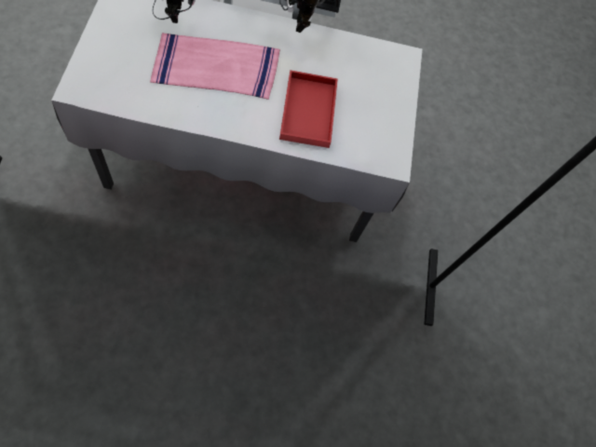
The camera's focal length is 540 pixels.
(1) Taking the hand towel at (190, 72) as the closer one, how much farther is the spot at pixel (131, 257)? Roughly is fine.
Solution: 0.4 m
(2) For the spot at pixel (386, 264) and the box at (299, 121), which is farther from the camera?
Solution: the spot at pixel (386, 264)
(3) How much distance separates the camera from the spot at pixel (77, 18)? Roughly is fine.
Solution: 3.1 m
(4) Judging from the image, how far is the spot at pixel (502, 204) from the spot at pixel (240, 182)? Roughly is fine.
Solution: 1.4 m
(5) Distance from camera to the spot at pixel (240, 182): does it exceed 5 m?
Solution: no
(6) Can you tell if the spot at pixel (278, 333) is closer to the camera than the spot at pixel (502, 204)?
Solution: yes
